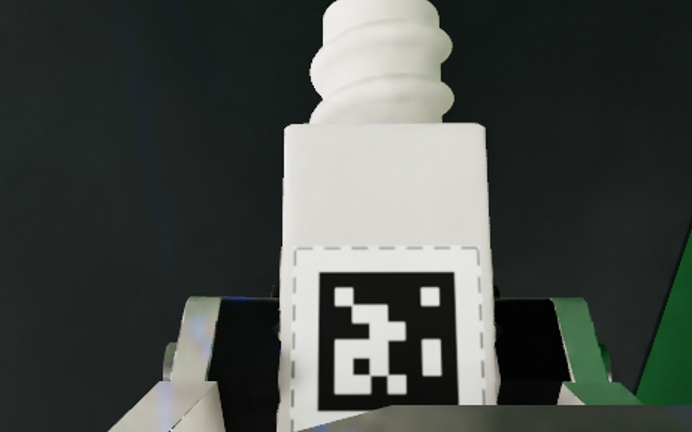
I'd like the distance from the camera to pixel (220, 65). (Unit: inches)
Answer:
9.1
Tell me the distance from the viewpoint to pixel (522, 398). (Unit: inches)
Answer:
4.5
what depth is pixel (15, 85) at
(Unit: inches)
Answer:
9.1
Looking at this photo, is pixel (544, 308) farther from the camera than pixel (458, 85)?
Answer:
No.
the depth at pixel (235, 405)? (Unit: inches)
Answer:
4.6
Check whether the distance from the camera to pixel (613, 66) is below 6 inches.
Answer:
No.
